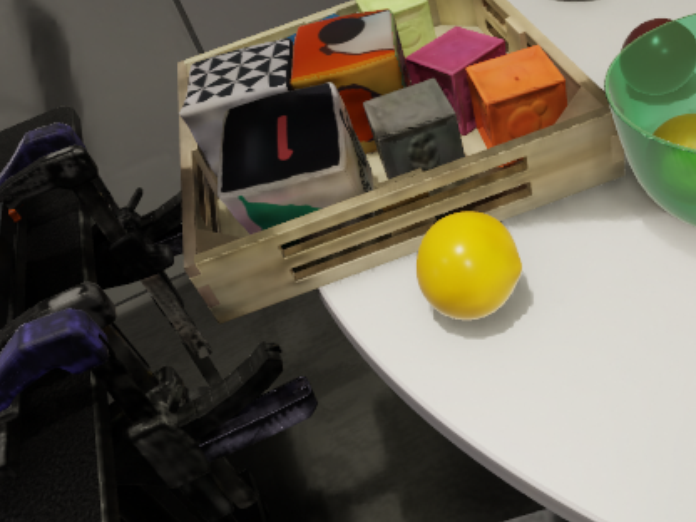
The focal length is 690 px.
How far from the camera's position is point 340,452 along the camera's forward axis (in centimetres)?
123.6

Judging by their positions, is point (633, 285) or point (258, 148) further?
point (258, 148)

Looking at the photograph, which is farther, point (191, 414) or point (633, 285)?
point (191, 414)

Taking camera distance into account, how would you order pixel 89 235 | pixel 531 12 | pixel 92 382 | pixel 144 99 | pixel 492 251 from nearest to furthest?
pixel 492 251 < pixel 92 382 < pixel 89 235 < pixel 531 12 < pixel 144 99

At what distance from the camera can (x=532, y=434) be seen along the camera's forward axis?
332 millimetres

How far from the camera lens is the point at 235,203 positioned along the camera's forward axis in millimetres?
426

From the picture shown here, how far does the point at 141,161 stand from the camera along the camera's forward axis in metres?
1.53

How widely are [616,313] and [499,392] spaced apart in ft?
0.26

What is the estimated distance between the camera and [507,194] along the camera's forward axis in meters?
0.46

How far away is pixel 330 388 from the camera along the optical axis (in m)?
1.35

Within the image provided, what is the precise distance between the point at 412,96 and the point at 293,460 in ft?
3.00

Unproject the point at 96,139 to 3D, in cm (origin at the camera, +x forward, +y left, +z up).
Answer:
(147.4, 51.5, 24.9)

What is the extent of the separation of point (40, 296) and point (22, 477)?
5.86 inches

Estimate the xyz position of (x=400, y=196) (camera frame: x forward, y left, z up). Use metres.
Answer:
(0.418, -0.032, 0.039)

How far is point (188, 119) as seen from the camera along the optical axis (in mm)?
504

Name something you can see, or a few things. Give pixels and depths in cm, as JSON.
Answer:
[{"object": "yellow toy fruit", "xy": [454, 281], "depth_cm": 36.1}]

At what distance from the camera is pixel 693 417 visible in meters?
0.31

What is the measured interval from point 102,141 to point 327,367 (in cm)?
65.9
